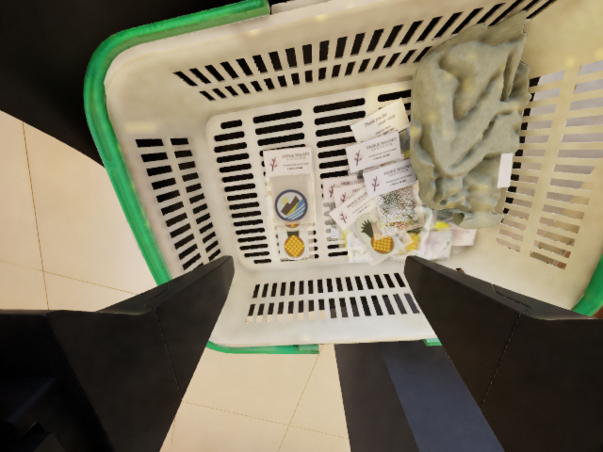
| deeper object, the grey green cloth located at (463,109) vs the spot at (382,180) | spot at (382,180) |
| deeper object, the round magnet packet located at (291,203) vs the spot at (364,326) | round magnet packet located at (291,203) |
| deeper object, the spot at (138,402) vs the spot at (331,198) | spot at (331,198) |
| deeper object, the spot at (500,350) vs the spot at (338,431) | spot at (338,431) |
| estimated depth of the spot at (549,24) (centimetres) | 17.9 |
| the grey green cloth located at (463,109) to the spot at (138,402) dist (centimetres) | 29.6 |
